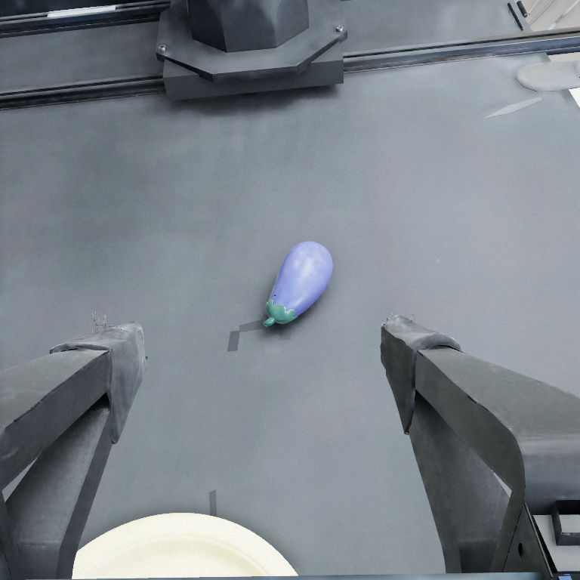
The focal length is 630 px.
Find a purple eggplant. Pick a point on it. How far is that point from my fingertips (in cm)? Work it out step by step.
Where the fingertips would meet: pixel (262, 328), depth ≈ 16.8 cm
Purple eggplant: pixel (307, 270), depth ≈ 47.6 cm
Forward = object depth − fingertip depth = 47.6 − 16.8 = 30.8 cm
Right of the fingertips ≈ 2.1 cm
Down from the fingertips ≈ -2.5 cm
Distance = √(forward² + right² + down²) = √(30.8² + 2.1² + (-2.5)²) = 31.0 cm
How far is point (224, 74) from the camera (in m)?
0.632
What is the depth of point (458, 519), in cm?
12.7
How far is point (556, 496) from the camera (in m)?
0.095
